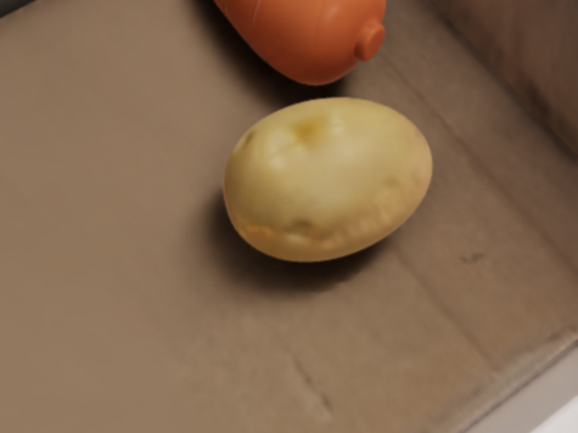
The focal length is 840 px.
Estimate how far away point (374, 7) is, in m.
0.194
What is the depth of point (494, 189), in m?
0.214
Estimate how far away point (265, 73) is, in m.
0.215
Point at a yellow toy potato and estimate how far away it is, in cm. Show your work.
Pixel: (354, 164)
Edges: (225, 203), (430, 152)
Apparent span = √((430 − 225)² + (203 − 152)²) = 211 px
True span ≈ 4.5 cm
Distance = focal length × true span ÷ apparent span = 840 × 4.5 ÷ 211 = 17.9 cm
